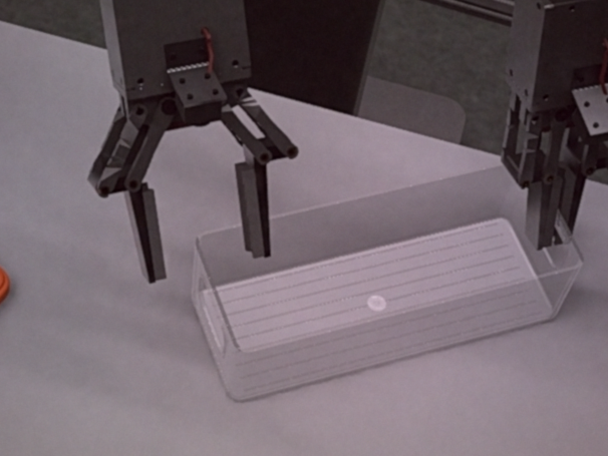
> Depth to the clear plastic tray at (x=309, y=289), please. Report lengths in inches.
around 46.1 inches
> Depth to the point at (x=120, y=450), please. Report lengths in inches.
around 42.8 inches
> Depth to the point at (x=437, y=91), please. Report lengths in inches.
around 85.0 inches
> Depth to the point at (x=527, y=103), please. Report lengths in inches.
around 41.9 inches
